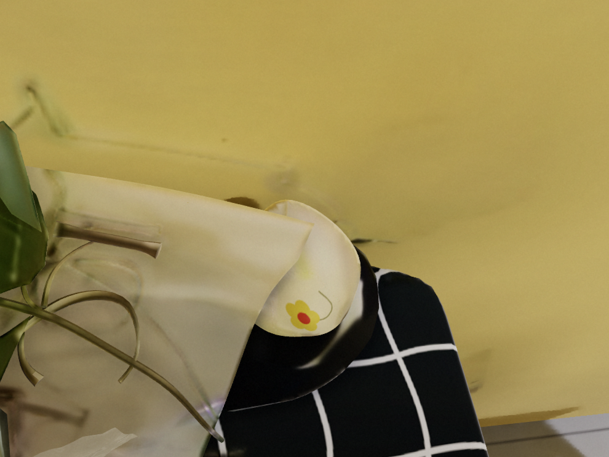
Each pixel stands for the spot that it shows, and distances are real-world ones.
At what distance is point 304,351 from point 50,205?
103 millimetres

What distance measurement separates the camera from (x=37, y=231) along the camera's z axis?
0.443 ft

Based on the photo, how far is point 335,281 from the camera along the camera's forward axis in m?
0.201

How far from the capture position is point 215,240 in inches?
7.04

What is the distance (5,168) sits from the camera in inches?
5.11

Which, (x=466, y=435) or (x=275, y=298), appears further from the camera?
(x=466, y=435)

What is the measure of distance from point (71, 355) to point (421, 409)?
13.9cm

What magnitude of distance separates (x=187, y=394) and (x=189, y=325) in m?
0.022

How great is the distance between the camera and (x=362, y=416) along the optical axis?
0.227 m

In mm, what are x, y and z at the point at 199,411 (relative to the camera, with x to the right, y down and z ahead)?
(-35, 60, 188)

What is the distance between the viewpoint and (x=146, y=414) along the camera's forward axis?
0.179 meters

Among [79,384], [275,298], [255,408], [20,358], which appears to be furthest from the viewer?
[255,408]

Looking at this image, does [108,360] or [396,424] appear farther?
[396,424]

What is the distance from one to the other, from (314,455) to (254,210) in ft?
0.341

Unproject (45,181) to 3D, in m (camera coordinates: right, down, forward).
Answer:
(-0.072, -0.013, 0.158)

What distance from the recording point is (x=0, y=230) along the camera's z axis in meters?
0.140

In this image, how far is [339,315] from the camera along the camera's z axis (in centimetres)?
20.0
